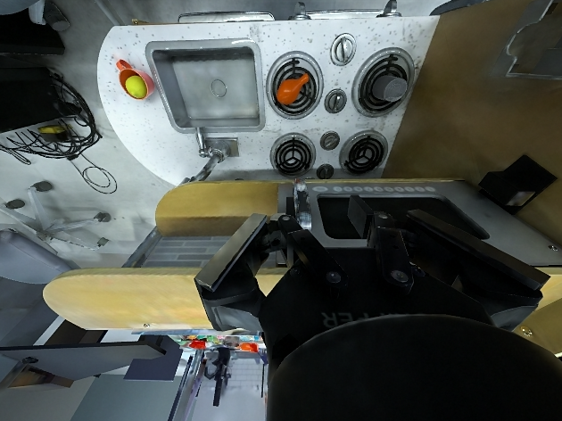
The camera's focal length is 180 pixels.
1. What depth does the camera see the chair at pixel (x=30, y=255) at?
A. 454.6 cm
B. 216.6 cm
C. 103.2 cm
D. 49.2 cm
C
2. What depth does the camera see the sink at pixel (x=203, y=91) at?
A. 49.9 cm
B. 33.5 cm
A
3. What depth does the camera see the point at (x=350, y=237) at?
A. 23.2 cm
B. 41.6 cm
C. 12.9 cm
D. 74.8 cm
A
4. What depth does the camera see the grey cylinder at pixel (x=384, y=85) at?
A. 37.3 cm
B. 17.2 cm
A
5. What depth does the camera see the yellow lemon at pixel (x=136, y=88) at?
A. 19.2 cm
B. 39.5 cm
B
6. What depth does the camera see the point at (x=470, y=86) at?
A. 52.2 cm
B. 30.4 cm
B
